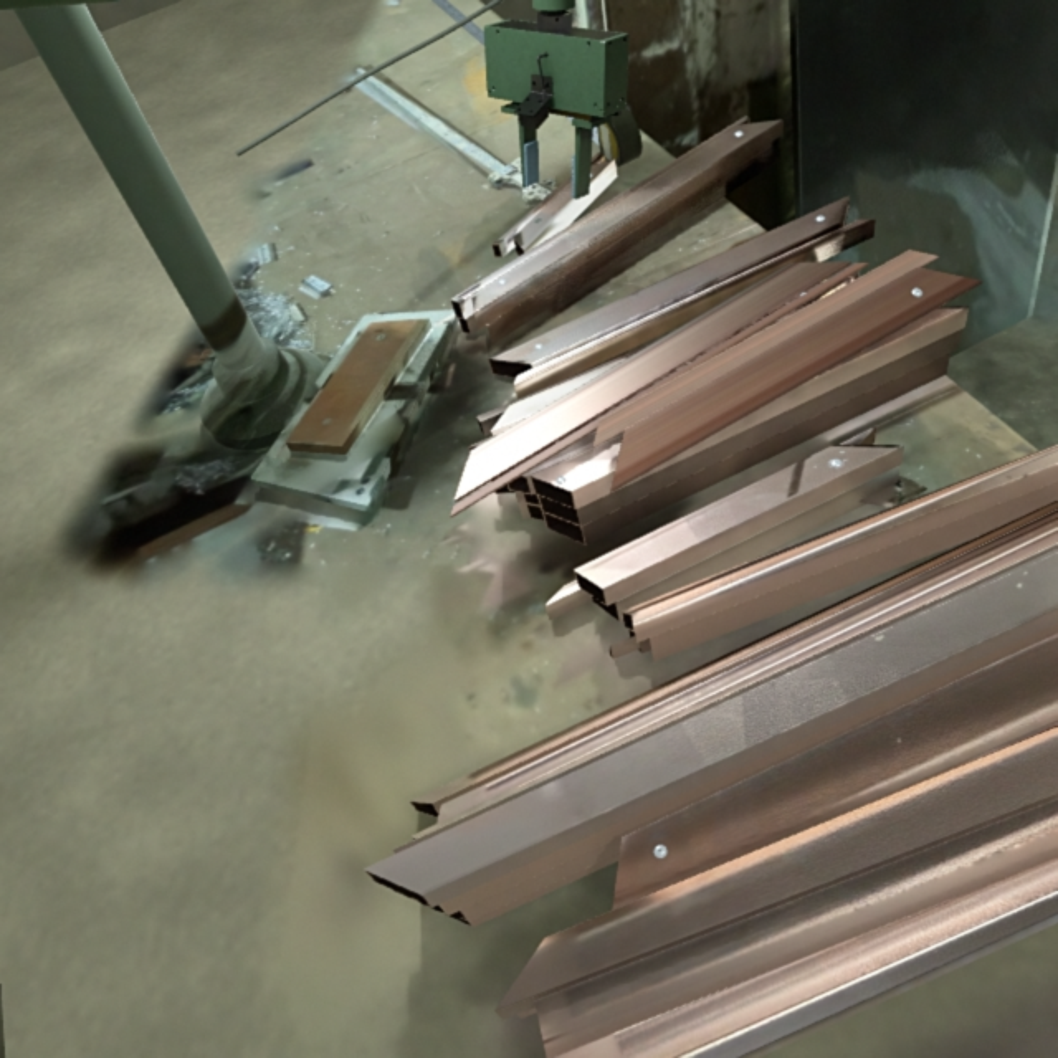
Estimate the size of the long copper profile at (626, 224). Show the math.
Actual size: about 43.6 cm
Opposite edges: (461, 328), (783, 127)
Size in the image = sqrt((783 - 461)^2 + (328 - 127)^2) = 380 px
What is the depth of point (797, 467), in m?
0.76
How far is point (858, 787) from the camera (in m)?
0.60
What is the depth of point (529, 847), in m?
0.58
